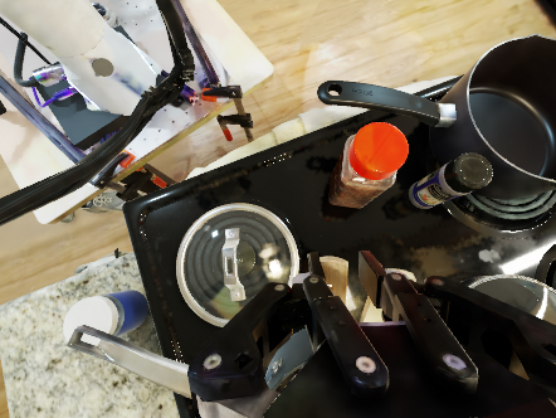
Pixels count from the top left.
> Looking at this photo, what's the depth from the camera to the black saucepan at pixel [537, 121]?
35.7 cm
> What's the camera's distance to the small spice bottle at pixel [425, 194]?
31.8 cm
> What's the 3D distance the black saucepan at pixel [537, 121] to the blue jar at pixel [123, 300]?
71.2 cm
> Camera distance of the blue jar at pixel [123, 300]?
36.1 cm
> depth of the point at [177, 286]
35.5 cm
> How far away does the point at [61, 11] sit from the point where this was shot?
37.4 cm
